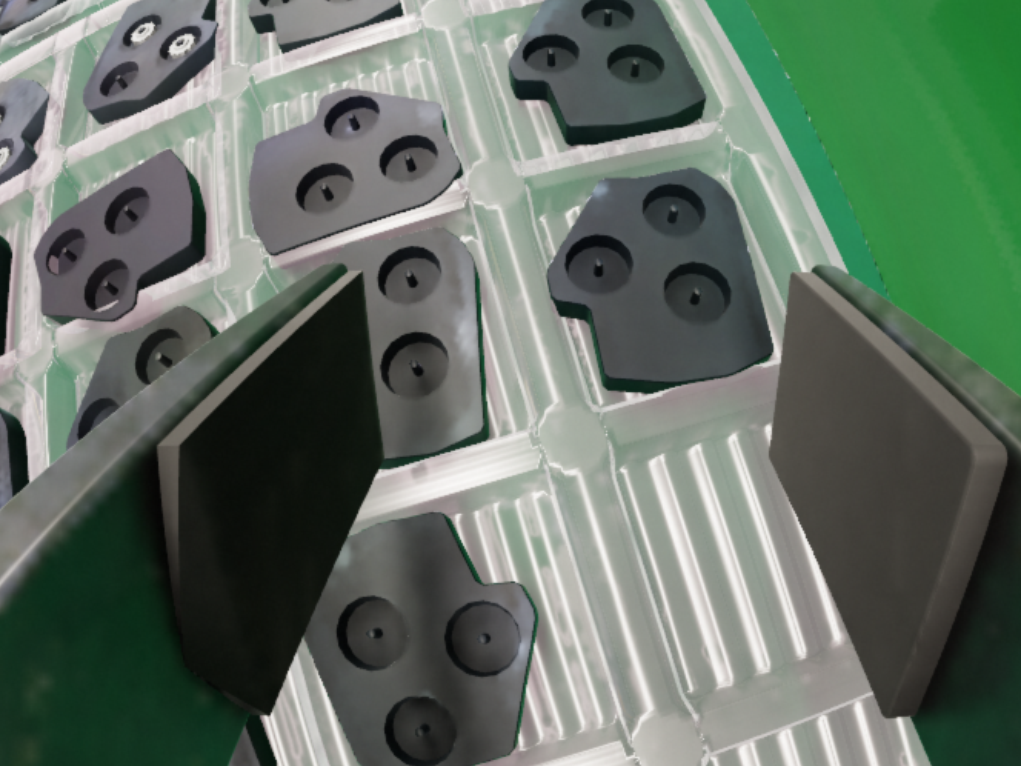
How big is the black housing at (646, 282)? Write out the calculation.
True size ≈ 4.0 cm
Endpoints: (555, 305), (750, 256)
Size in the image = √((750 − 555)² + (305 − 256)²) = 201 px
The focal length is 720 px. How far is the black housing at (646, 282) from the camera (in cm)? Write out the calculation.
Depth = focal length × true size ÷ size in the image = 720 × 4.0 ÷ 201 = 14.3 cm
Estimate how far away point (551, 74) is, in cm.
14.7
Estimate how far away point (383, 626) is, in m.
0.12
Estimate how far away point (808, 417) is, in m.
0.09
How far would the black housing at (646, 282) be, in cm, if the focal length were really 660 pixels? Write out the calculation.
Depth = focal length × true size ÷ size in the image = 660 × 4.0 ÷ 201 = 13.1 cm
